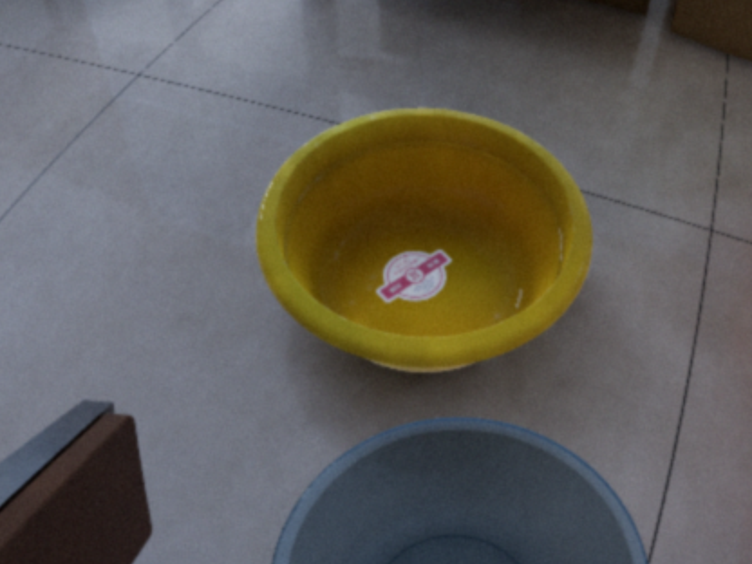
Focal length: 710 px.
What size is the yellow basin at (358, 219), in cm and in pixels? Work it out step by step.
True span ≈ 29.5 cm
Opposite edges: (254, 240), (592, 240)
Span in pixels = 592 − 254 = 338 px
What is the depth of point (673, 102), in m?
0.94
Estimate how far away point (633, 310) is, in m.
0.71
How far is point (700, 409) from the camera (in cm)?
63.8
